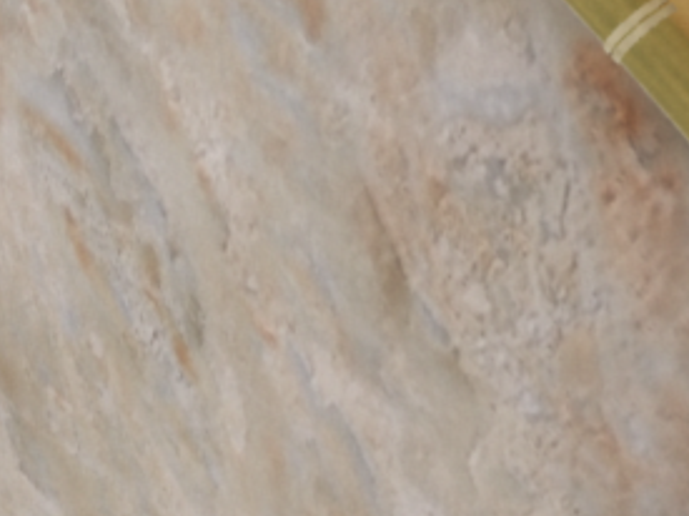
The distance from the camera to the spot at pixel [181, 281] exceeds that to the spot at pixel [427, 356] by 49 millimeters.
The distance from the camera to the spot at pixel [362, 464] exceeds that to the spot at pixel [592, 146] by 69 millimeters.
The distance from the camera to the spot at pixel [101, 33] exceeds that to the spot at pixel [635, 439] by 71 millimeters.
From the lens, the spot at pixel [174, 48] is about 300 millimeters away.
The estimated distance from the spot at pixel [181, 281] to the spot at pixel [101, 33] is 45 millimeters.
